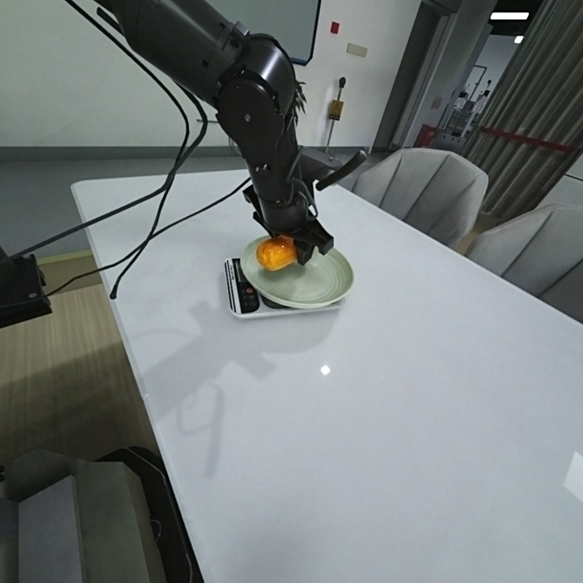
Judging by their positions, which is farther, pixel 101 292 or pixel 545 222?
pixel 101 292

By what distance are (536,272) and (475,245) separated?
196mm

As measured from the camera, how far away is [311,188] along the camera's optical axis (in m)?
0.31

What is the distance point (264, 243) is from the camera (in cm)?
36.3

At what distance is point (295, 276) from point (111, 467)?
0.60 meters

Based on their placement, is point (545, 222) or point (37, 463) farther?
point (545, 222)

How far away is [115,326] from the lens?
1184 millimetres

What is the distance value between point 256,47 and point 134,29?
8.4 cm

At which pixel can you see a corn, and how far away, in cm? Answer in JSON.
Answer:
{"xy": [286, 253], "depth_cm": 36.9}

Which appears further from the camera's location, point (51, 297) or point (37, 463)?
point (51, 297)

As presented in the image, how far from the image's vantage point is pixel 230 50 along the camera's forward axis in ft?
0.58

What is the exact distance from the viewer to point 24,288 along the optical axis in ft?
1.21

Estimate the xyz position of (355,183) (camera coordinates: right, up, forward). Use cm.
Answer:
(26.9, 45.6, 103.8)

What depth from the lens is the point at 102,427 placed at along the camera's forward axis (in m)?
0.89

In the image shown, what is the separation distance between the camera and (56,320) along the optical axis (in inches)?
45.61

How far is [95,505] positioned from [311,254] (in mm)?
675

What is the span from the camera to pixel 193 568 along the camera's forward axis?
627 mm

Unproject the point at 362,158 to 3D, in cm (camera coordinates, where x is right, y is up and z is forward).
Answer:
(6.0, 11.2, 20.8)
